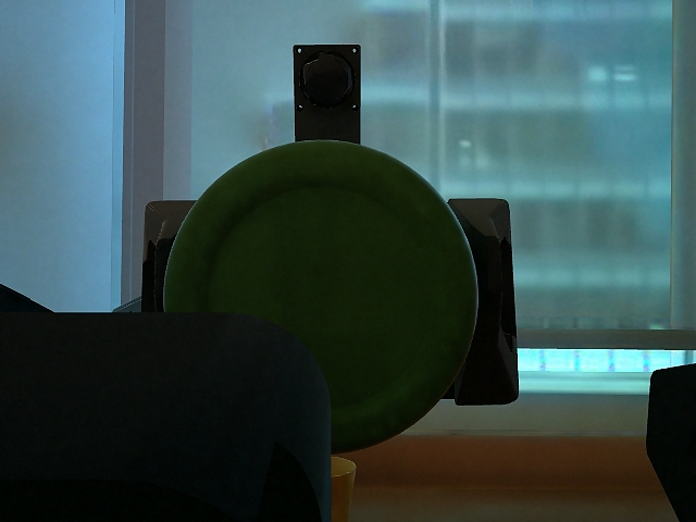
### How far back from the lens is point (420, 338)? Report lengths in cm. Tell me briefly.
About 12.3 centimetres from the camera.

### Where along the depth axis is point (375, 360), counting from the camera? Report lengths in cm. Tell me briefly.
It's 12.3 centimetres away.

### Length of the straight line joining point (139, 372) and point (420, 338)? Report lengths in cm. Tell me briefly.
About 9.3 centimetres, straight-line.

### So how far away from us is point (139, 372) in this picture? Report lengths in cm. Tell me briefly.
It's about 3.2 centimetres away.

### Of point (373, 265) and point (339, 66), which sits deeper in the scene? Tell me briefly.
That's point (339, 66).

